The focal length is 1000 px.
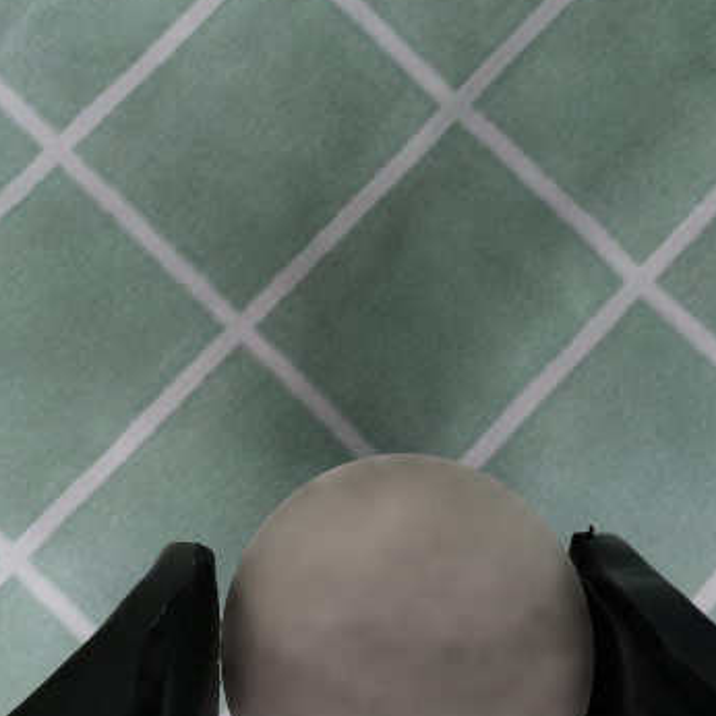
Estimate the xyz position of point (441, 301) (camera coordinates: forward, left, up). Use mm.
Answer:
(152, -13, 9)

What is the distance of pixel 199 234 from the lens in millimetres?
152

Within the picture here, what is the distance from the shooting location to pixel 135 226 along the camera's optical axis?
0.15 meters

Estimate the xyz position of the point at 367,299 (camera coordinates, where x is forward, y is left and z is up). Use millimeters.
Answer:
(153, -1, 9)

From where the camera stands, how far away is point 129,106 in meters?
0.15

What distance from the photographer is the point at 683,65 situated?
15.2cm

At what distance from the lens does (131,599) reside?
0.10 meters

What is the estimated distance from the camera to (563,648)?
0.10 metres

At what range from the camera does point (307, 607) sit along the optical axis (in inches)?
3.81

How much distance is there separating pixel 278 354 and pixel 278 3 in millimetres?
55

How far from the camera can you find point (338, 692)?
9.4 centimetres

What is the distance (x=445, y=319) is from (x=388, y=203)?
20 millimetres

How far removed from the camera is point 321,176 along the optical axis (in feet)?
0.50

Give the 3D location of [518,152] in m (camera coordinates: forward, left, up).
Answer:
(0.151, -0.025, 0.032)
